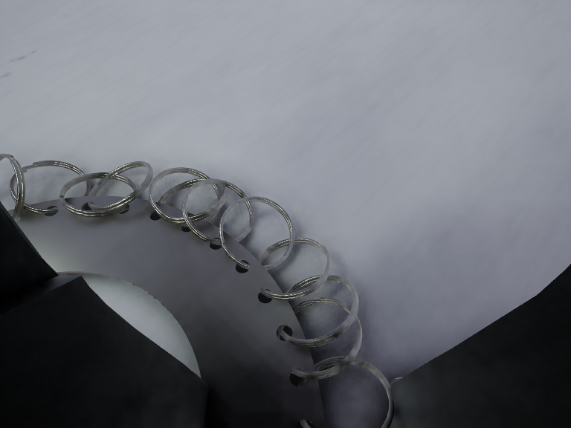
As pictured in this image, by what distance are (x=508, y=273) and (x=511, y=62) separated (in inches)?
4.12

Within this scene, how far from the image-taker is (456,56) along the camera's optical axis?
0.176 metres

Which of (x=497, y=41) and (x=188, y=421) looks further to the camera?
(x=497, y=41)

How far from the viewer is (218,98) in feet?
0.538

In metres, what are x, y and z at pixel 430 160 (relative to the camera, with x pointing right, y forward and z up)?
(0.052, 0.143, 0.019)

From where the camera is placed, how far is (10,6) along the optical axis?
0.207 meters

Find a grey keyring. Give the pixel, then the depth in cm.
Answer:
[249, 371], 9.7 cm

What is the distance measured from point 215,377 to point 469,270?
3.12 inches

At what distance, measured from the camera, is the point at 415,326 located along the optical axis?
111 mm

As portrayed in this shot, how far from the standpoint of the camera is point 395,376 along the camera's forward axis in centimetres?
10.4

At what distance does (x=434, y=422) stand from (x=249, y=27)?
18.1cm

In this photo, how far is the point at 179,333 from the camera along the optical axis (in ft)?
0.364

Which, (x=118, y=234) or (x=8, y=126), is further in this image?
(x=8, y=126)

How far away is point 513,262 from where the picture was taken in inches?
4.75

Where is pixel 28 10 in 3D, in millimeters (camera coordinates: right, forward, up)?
(-132, 204, 105)

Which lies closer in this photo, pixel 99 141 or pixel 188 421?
pixel 188 421

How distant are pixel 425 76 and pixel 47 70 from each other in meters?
0.166

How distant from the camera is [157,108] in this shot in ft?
0.530
